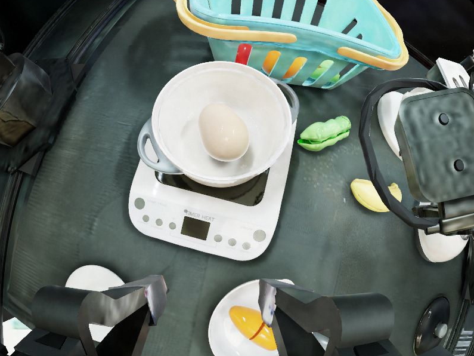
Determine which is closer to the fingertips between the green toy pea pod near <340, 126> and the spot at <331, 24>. The green toy pea pod near <340, 126>
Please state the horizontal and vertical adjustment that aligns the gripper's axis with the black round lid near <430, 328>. Right by 364 mm; down by 159 mm
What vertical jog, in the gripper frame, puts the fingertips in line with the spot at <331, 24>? Up by 331 mm
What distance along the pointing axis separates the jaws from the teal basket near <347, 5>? Roughly 85 mm
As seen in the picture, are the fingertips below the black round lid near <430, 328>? No
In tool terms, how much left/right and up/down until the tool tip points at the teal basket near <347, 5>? Right by 193 mm; up by 342 mm
